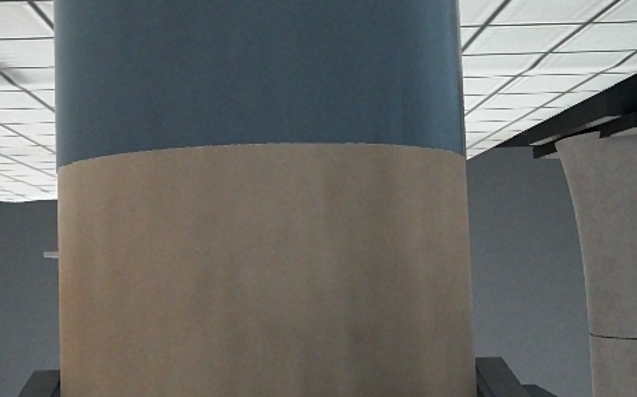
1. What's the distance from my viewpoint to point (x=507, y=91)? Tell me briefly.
47.2 cm or so.
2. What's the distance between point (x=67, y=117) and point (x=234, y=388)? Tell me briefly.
Around 4.6 cm.
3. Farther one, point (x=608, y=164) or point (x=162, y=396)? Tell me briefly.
Point (x=608, y=164), I'd say.
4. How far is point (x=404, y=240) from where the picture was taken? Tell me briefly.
Somewhere near 12.0 cm.
